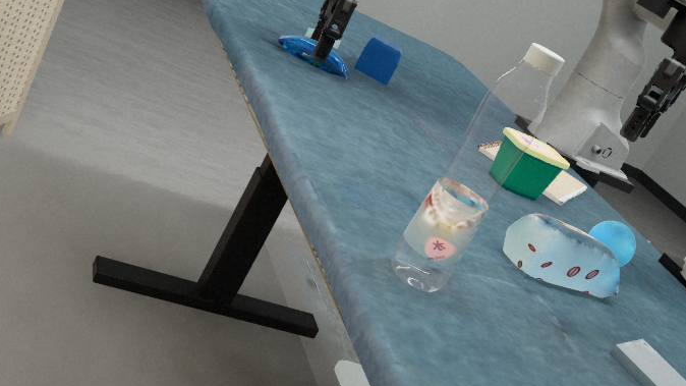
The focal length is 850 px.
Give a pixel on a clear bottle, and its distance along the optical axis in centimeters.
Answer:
(455,191), 71.8 centimeters

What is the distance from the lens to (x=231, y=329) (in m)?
1.964

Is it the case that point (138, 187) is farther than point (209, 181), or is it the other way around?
point (209, 181)

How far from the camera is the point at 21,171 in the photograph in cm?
212.3

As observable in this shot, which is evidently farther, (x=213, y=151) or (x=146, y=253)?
(x=213, y=151)

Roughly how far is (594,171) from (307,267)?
104.9 cm

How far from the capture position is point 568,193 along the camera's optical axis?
1343mm

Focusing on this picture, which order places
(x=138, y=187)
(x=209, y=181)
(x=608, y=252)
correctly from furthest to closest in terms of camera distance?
(x=209, y=181)
(x=138, y=187)
(x=608, y=252)

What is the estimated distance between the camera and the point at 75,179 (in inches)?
87.37

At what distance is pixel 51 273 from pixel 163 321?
256 millimetres

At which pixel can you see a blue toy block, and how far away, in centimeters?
(383, 53), 139.2 centimeters

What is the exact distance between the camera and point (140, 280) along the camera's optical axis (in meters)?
1.901

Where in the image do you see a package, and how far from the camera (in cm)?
[580, 255], 93.0 cm

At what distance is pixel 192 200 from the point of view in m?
2.447

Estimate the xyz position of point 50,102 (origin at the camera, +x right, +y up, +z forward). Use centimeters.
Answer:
(-87.2, 27.0, 255.1)

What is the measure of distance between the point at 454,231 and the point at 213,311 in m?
1.338

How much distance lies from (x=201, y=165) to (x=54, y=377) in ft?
3.989

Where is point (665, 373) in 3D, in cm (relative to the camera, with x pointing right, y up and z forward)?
(32.1, -18.0, 84.0)

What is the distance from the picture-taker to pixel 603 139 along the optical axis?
62.55 inches

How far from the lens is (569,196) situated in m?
1.334

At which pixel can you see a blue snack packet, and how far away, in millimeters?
(302,45), 1268 millimeters
